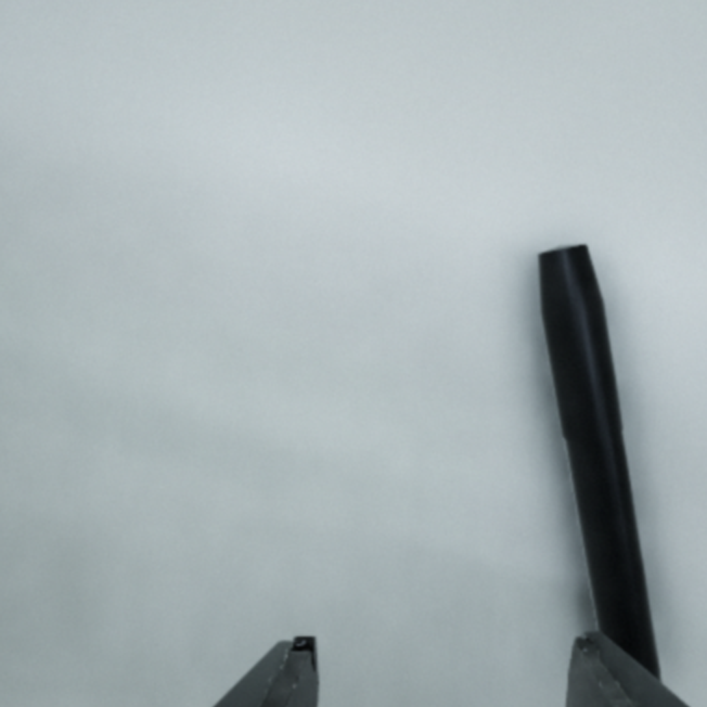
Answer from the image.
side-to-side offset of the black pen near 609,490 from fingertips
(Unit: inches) 1.5in to the right
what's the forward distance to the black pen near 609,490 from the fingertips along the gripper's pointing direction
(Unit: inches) 2.1in
